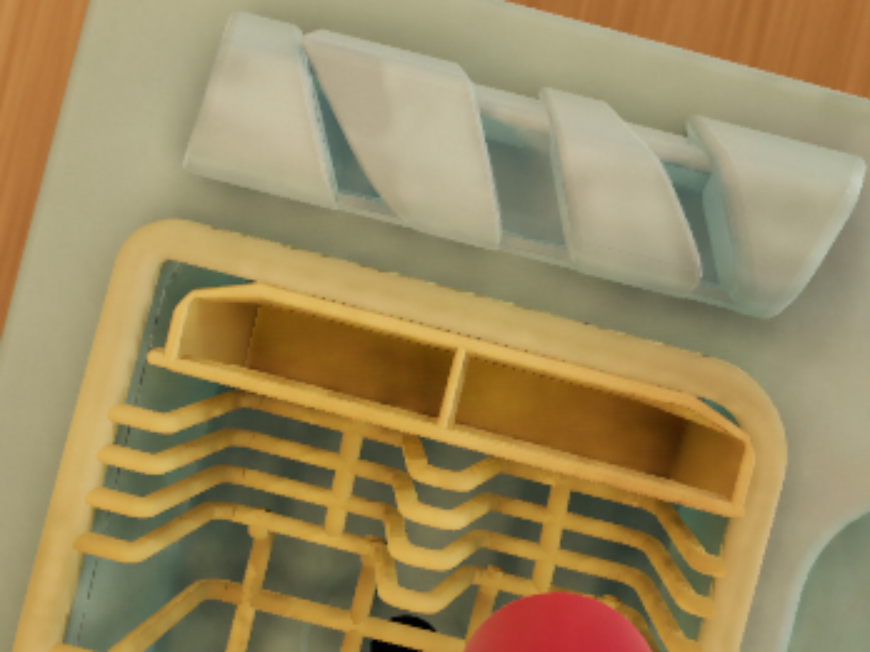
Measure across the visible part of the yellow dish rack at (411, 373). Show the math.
True size ≈ 13.1 cm
Edge pixels: (65, 442), (747, 617)
Apparent size = √((747 − 65)² + (617 − 442)²) = 704 px
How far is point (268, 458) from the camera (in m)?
0.273
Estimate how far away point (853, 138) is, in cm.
21.8
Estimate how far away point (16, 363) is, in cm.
22.0
